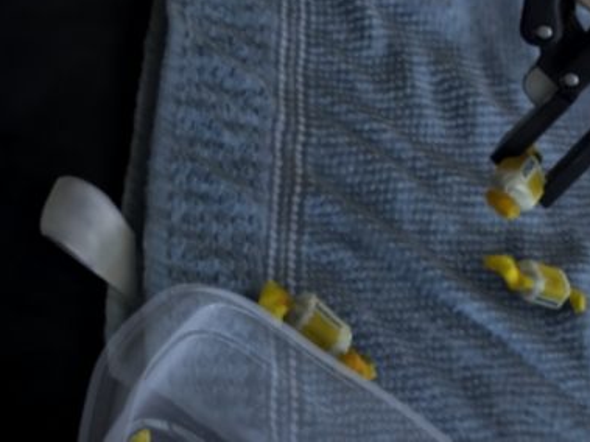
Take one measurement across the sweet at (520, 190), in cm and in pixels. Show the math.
Real size: about 2.0 cm
Edges: (503, 160), (531, 208)
Size in the image = sqrt((531 - 503)^2 + (208 - 160)^2) = 56 px
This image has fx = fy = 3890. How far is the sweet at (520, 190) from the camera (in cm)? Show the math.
Depth = focal length * real size / size in the image = 3890 * 2.0 / 56 = 138.9 cm
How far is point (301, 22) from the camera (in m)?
1.525
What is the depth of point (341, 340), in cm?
136.6
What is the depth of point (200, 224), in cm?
137.5
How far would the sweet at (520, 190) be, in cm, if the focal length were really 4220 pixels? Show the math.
Depth = focal length * real size / size in the image = 4220 * 2.0 / 56 = 150.7 cm
